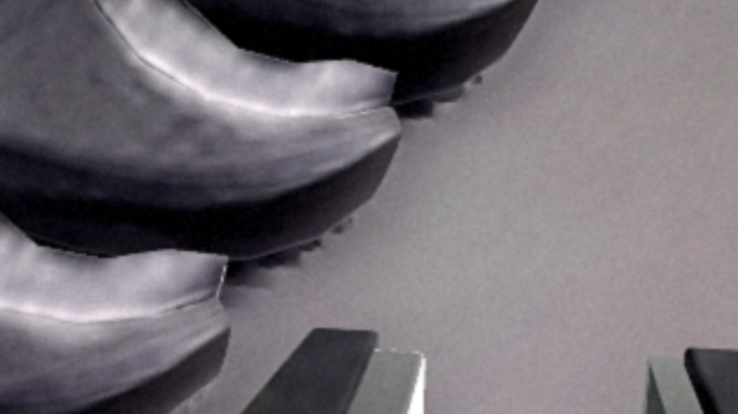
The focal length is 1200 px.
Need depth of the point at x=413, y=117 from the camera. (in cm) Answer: Around 14 centimetres
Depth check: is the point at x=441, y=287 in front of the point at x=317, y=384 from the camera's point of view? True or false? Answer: False
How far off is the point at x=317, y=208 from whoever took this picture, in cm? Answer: Around 11 centimetres
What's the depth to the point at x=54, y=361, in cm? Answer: Around 10 centimetres
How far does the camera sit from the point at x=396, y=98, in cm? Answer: Around 13 centimetres
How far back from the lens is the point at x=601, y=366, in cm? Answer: Around 12 centimetres
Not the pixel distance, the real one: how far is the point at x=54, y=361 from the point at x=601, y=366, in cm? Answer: Around 6 centimetres
